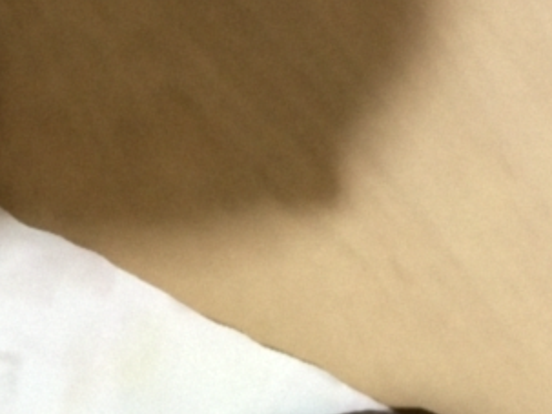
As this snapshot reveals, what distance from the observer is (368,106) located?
0.266 m

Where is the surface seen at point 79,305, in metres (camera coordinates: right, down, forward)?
(-0.045, 0.022, 0.284)

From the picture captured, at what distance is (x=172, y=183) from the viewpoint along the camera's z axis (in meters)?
0.277

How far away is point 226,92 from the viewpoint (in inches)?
10.62

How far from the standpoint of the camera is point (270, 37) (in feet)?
0.871

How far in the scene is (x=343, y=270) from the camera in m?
0.275

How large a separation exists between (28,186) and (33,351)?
0.039 meters

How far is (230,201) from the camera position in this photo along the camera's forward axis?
0.276 metres

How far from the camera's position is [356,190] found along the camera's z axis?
0.887 ft

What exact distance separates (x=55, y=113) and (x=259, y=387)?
7.7cm

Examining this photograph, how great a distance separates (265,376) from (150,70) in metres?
0.074

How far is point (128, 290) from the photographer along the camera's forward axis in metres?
0.281

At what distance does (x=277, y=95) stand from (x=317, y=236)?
3.3cm

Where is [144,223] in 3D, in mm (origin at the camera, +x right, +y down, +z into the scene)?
(-30, 4, 280)

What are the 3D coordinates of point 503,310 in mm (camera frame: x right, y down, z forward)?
(51, 23, 272)

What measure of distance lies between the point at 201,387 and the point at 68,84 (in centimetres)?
7.5

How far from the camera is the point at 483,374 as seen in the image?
0.276 metres
